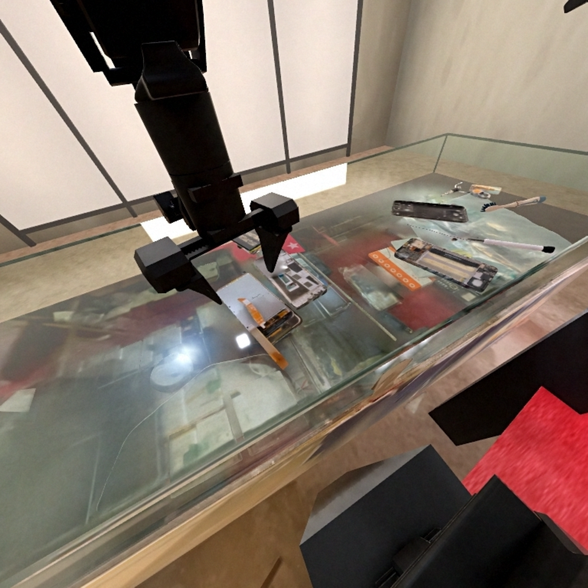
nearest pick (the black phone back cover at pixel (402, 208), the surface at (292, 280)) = the surface at (292, 280)
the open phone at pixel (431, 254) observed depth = 0.361 m
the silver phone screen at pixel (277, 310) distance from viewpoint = 0.308 m
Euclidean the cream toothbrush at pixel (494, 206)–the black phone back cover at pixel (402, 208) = 0.175 m
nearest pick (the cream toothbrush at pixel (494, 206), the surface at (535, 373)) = the cream toothbrush at pixel (494, 206)
